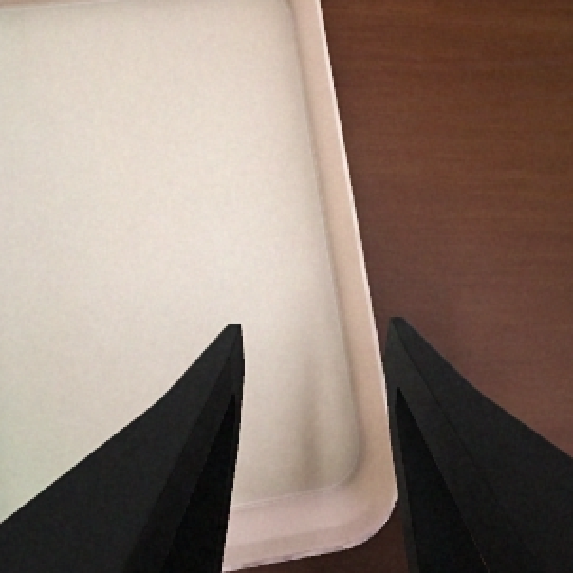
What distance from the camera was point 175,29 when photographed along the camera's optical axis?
0.242 m

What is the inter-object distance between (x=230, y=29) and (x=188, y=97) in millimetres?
41

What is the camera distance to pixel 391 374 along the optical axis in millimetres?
105

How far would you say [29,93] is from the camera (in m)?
0.238

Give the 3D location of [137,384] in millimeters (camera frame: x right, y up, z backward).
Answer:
(-65, -42, -229)

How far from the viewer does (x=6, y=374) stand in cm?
22.9

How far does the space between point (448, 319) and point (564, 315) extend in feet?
0.188

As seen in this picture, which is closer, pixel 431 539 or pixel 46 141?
pixel 431 539

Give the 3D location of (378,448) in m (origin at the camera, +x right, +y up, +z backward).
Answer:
(0.037, -0.064, -0.206)

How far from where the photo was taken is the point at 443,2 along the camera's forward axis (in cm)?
25.0

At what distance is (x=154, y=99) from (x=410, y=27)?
0.444 feet

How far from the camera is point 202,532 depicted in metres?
0.094

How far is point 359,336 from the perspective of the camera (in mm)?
209

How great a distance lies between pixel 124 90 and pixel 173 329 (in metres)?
0.116

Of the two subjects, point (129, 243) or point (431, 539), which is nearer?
point (431, 539)

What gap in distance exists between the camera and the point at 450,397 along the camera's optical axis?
74mm

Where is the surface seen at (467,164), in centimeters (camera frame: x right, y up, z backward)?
(9.1, 6.1, -24.4)

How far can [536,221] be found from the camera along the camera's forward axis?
0.243 metres

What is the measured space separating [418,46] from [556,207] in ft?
0.354
